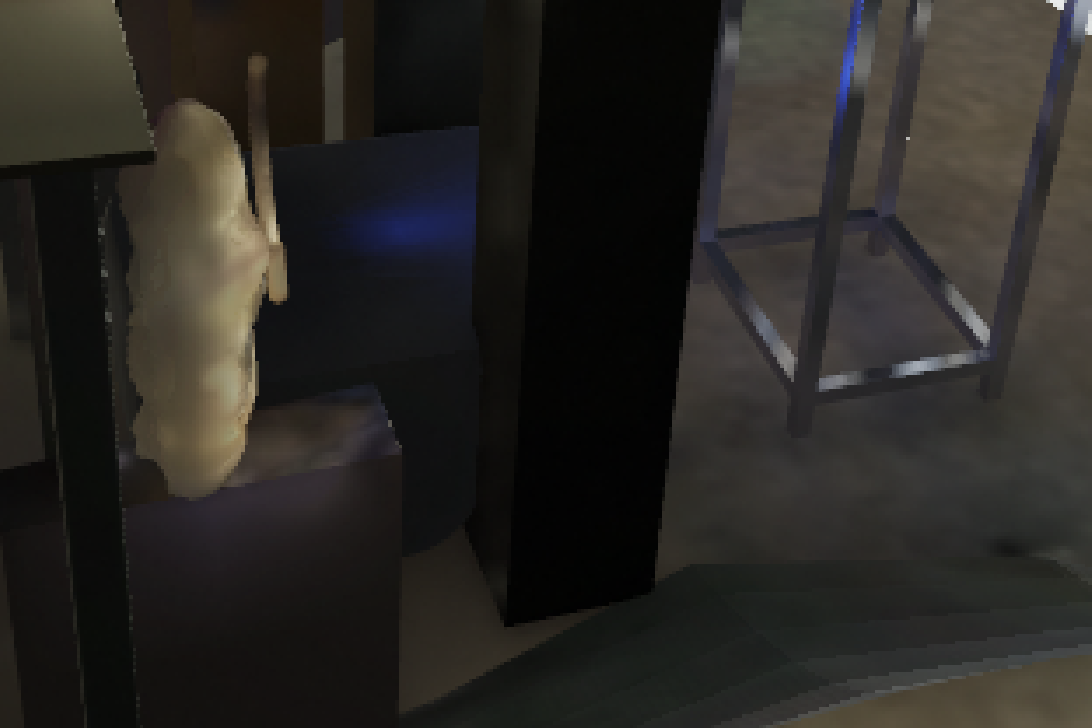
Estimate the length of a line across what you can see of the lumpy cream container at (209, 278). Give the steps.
True size: about 10.1 cm
Endpoints: (129, 283), (286, 274)
Size in pixels = sqrt((286 - 129)^2 + (283 - 274)^2) = 157 px
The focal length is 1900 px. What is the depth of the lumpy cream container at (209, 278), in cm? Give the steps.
Distance from the camera = focal length * true size / size in pixels = 1900 * 10.1 / 157 = 122.2 cm
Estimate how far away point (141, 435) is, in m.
1.293
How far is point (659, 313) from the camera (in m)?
1.568
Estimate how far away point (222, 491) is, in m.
1.357
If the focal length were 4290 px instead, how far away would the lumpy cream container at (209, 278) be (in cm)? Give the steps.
Distance from the camera = focal length * true size / size in pixels = 4290 * 10.1 / 157 = 276.0 cm
